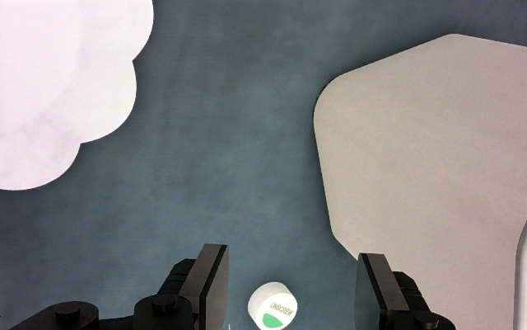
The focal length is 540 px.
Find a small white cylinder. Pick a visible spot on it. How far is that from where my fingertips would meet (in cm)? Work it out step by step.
Where the fingertips would meet: at (291, 287), depth ≈ 15.3 cm
Small white cylinder: at (270, 296), depth ≈ 34.7 cm
Forward = object depth - fingertip depth = 34.7 - 15.3 = 19.4 cm
Right of the fingertips ≈ -0.4 cm
Down from the fingertips ≈ 5.0 cm
Total distance = sqrt(forward^2 + right^2 + down^2) = sqrt(19.4^2 + (-0.4)^2 + 5.0^2) = 20.0 cm
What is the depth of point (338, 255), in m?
0.378
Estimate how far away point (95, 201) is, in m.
0.286
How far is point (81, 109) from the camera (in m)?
0.252
